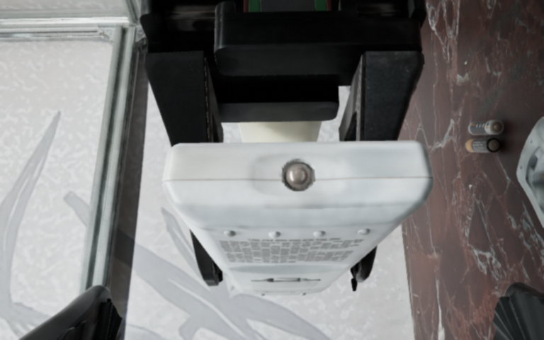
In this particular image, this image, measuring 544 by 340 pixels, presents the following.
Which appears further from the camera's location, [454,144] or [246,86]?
[454,144]

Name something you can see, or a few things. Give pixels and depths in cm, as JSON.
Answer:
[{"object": "white remote control", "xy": [227, 203], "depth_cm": 10.2}, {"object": "battery", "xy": [494, 143], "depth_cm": 40.6}]

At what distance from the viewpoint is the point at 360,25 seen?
196 mm

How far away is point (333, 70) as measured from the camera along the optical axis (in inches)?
8.32

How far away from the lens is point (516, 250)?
38.4cm

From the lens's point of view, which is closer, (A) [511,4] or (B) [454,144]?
(A) [511,4]

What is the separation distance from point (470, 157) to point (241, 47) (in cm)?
32.5

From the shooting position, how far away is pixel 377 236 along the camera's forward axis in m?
0.120

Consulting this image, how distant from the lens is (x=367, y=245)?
132 millimetres

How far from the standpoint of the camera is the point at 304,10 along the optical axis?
0.654ft

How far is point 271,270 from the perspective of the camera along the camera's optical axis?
0.591 ft

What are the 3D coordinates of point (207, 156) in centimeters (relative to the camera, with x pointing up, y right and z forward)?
(0.2, -1.2, 10.4)

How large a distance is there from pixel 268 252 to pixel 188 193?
4.0cm

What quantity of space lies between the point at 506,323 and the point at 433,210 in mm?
477

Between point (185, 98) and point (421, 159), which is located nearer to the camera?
point (421, 159)

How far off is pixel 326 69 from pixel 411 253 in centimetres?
49.2

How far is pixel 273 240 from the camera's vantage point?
0.120 meters

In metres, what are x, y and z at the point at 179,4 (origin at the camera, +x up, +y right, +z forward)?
(0.059, -0.033, 0.207)
